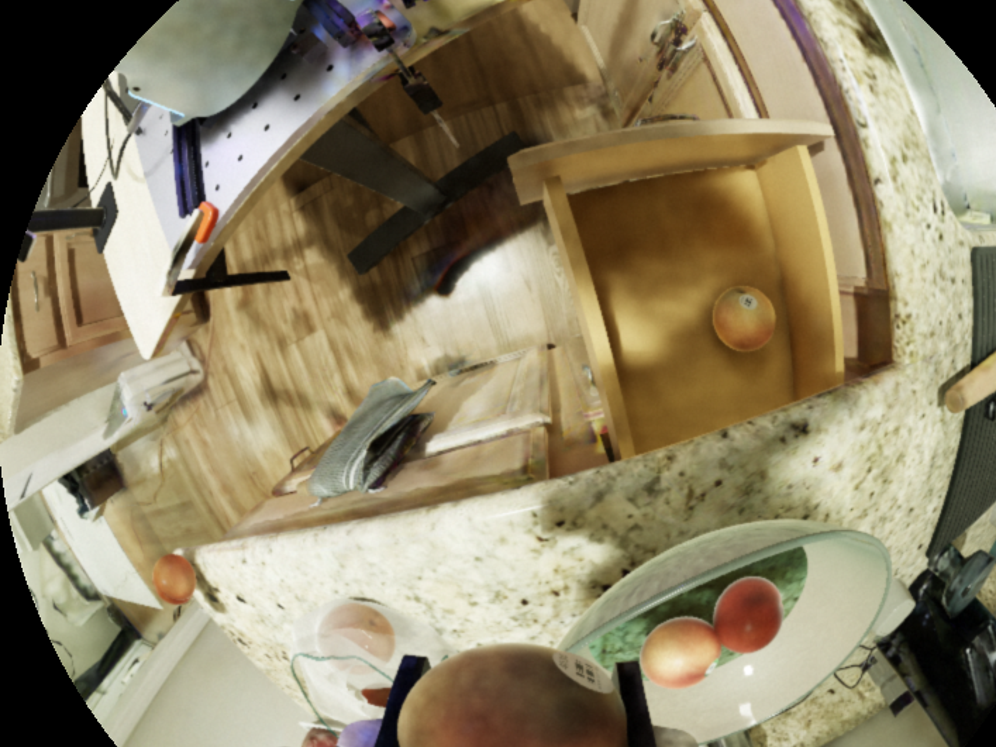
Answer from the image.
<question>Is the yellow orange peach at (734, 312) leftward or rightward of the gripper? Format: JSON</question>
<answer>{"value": "right"}</answer>
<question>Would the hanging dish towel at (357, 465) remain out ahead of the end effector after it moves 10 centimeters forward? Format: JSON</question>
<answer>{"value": true}</answer>
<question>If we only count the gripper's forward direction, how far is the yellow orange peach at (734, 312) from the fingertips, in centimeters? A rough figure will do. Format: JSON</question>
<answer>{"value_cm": 26}</answer>
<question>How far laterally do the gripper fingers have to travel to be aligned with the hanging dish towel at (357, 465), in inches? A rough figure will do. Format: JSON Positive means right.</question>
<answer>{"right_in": -8}</answer>
